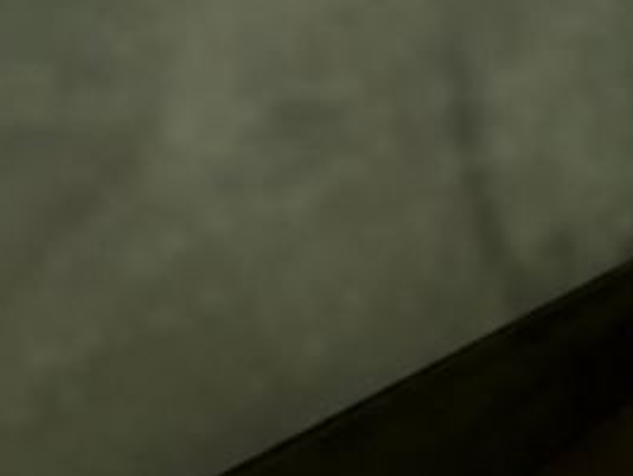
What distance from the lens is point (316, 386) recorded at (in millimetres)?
349

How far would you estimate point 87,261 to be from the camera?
0.270m

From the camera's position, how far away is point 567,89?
1.323 ft

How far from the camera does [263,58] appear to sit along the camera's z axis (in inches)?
11.33

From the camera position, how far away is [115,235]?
0.898ft

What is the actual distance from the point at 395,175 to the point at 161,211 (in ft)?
0.323

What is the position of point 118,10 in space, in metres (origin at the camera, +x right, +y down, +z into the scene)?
(-0.050, -0.060, 0.253)

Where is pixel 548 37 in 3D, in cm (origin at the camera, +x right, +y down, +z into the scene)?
(10.1, -8.8, 38.1)

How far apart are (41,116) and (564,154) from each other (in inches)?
9.93

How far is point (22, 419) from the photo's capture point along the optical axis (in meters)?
0.273

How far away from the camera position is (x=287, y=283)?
12.73 inches

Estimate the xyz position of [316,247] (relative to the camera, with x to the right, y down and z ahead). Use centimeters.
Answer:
(0.1, 0.3, 32.7)

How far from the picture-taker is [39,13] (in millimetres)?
241

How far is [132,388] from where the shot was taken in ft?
0.964

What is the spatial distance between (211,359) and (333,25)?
118 millimetres
